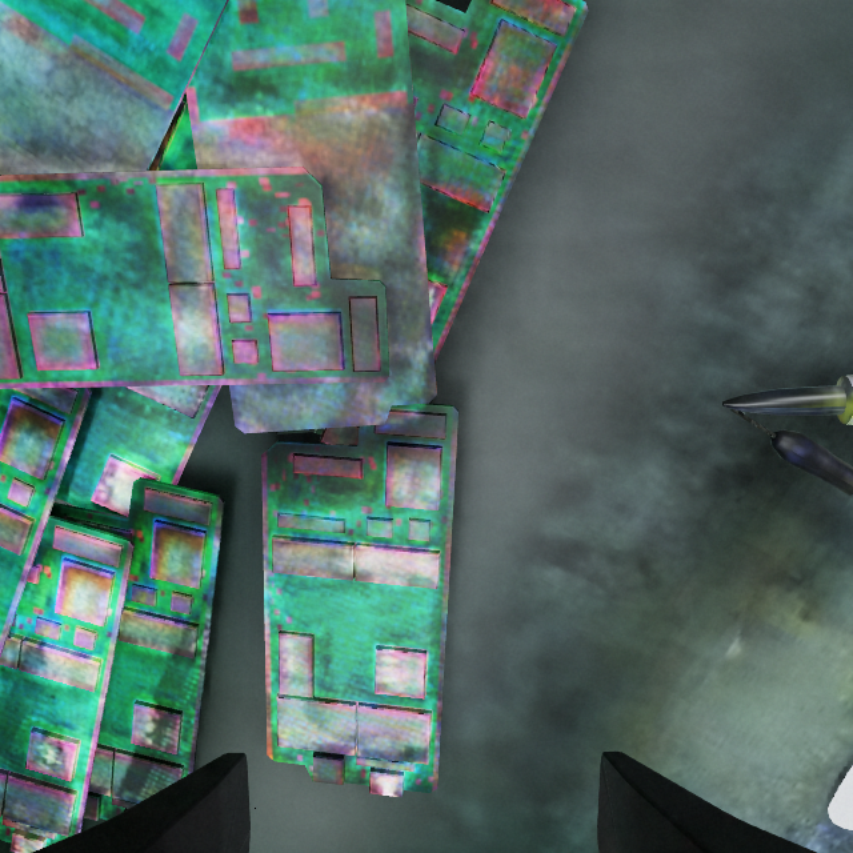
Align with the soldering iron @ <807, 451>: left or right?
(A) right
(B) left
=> (A)
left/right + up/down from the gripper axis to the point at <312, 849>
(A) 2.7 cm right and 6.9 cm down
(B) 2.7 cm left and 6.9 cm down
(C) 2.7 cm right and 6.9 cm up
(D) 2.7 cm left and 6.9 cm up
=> (B)
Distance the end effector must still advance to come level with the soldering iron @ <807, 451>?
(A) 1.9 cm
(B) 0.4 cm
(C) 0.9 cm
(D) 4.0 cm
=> (D)
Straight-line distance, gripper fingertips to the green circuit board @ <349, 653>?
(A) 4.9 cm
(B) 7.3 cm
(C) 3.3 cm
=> (B)
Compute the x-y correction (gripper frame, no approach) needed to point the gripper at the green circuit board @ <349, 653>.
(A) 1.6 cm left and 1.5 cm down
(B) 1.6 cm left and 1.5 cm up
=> (A)
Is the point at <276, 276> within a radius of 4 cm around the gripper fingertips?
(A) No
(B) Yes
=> (A)
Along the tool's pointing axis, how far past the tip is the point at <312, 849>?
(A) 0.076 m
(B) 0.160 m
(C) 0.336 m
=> (A)
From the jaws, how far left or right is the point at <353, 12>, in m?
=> 0.012 m left.
